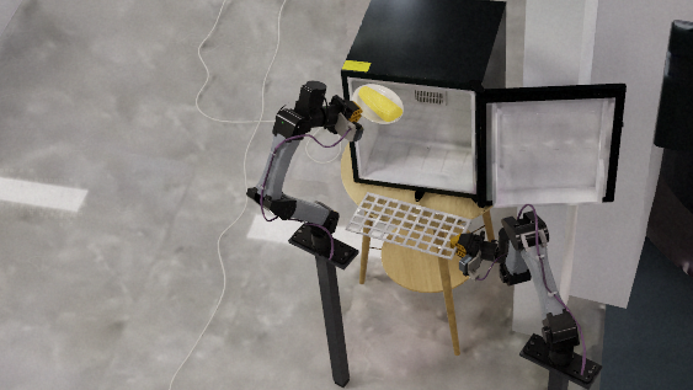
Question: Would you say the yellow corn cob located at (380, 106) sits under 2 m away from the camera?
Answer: Nope.

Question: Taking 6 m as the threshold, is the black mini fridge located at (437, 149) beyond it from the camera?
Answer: Nope.

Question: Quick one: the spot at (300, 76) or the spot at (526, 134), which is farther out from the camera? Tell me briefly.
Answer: That's the spot at (300, 76).

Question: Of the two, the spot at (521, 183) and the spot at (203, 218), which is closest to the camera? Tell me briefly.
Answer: Pretty sure it's the spot at (521, 183).

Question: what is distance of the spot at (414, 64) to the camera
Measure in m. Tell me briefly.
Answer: Estimated at 3.3 m.

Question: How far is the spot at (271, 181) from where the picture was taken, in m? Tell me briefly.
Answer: It's roughly 3.1 m from the lens.

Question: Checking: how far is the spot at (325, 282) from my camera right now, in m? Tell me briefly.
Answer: I'd say 3.6 m.

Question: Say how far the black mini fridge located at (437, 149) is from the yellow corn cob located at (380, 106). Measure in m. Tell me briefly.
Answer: roughly 0.5 m

